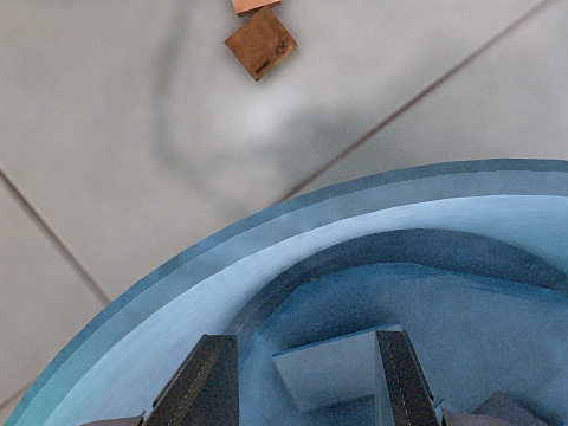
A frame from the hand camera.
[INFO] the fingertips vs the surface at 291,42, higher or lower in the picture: lower
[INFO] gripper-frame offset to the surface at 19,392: 17.3 cm left; 8.3 cm down; 14.1 cm forward
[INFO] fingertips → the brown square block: 17.1 cm
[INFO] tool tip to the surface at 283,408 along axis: 10.7 cm
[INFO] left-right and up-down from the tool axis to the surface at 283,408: 2.0 cm left; 7.2 cm down
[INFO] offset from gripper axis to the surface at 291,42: 1.7 cm left; 10.5 cm up
